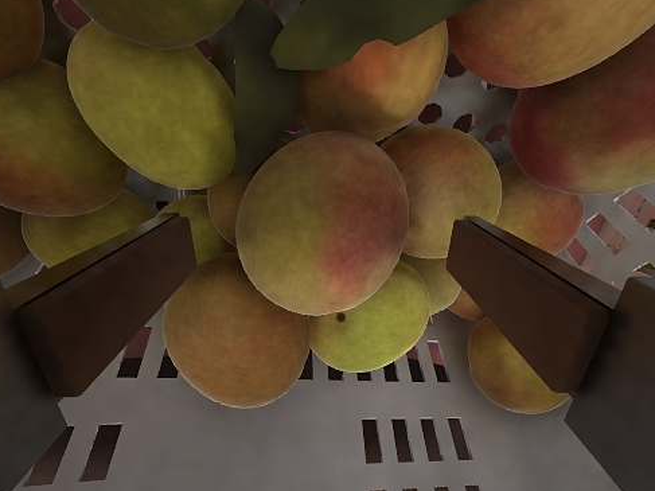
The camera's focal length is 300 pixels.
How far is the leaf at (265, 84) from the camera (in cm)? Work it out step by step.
Physical span ≈ 1.8 cm
Edges: (235, 84), (296, 85)
Apparent span = √((296 - 235)² + (85 - 84)²) = 61 px
Depth = focal length · physical span / apparent span = 300 · 1.8 / 61 = 8.9 cm
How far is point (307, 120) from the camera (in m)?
0.102
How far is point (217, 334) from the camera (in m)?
0.102
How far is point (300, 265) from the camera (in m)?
0.079
